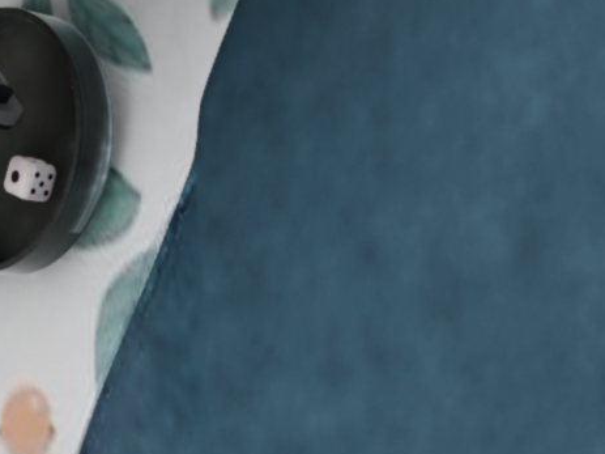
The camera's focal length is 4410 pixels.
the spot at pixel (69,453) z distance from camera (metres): 1.36
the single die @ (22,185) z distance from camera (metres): 1.37
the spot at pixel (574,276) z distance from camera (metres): 1.22
